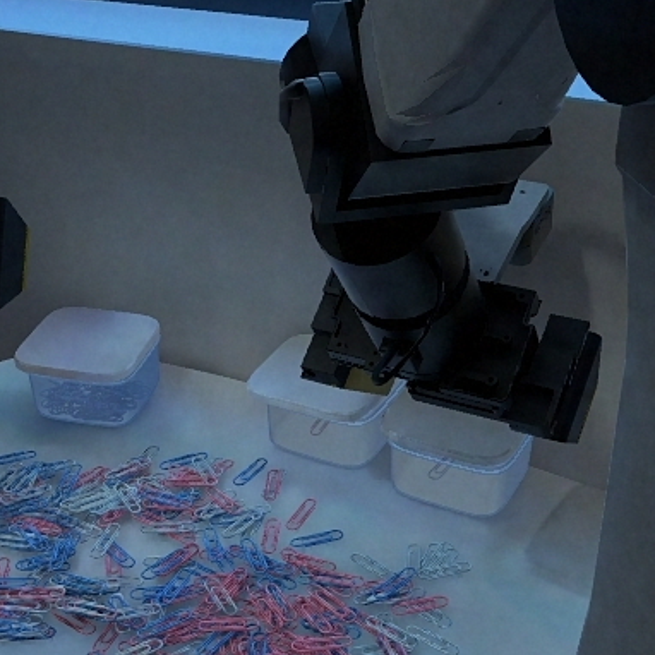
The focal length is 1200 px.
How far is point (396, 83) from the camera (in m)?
0.385
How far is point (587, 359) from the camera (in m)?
0.592
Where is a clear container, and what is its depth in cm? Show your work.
Position in the image: (480, 487)
Opposite edges: (391, 480), (524, 475)
Apparent size = √((524 - 391)² + (480 - 475)²) = 133 px
Real size ≈ 7.9 cm
Distance from the camera = focal length × real size / apparent size = 1200 × 7.9 / 133 = 71.3 cm
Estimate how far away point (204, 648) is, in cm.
60.5
